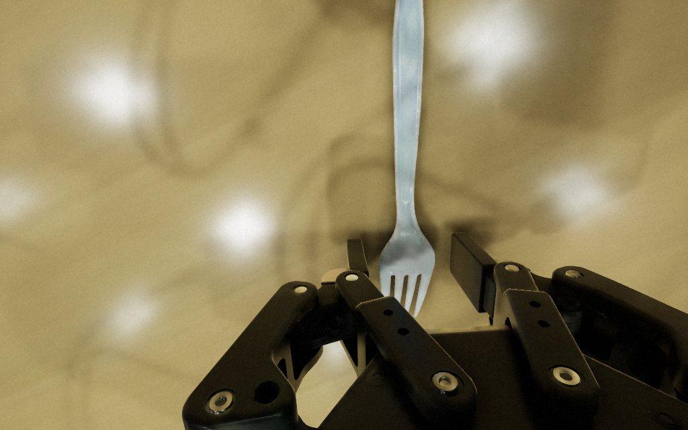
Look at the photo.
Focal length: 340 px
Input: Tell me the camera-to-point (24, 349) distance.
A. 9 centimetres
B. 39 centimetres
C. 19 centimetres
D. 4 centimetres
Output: C
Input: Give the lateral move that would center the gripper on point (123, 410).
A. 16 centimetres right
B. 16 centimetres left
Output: B
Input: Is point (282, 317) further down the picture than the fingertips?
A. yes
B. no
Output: A
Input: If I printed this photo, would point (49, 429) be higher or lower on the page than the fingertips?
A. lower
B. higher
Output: A
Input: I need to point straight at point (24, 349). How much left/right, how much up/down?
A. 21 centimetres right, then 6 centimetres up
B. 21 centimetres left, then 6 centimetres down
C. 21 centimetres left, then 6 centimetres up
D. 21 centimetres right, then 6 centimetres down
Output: B
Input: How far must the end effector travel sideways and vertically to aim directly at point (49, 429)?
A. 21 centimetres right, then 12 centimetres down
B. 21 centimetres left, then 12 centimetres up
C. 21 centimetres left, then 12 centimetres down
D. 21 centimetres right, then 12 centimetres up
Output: C
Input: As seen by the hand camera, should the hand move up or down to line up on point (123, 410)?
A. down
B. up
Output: A
